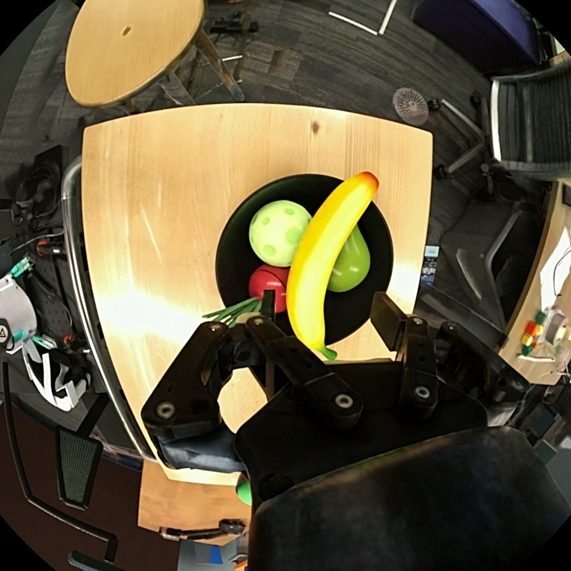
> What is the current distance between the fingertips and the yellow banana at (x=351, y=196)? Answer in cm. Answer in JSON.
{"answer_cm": 8.4}
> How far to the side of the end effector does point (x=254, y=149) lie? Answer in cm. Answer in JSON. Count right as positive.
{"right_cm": -5.2}
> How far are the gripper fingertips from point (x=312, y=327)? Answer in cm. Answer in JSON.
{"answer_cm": 6.6}
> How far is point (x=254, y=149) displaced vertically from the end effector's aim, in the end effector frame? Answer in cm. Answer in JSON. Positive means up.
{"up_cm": 11.6}
